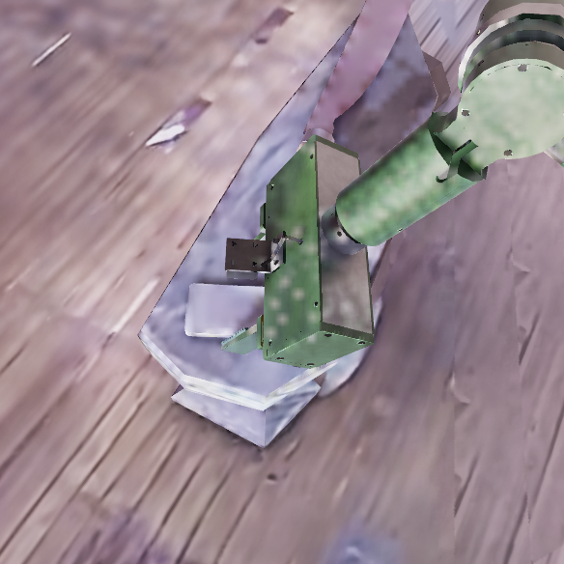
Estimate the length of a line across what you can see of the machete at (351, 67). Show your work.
Actual size ≈ 5.0 cm
Opposite edges: (338, 61), (374, 78)
Apparent size = √((374 − 338)² + (78 − 61)²) = 40 px
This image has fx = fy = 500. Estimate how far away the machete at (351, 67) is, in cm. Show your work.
Distance from the camera = focal length × actual size / apparent size = 500 × 5.0 / 40 = 62.5 cm
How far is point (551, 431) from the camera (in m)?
0.55
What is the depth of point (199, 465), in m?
0.52
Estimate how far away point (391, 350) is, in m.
0.58
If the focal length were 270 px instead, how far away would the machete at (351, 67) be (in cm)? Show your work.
Distance from the camera = focal length × actual size / apparent size = 270 × 5.0 / 40 = 33.8 cm
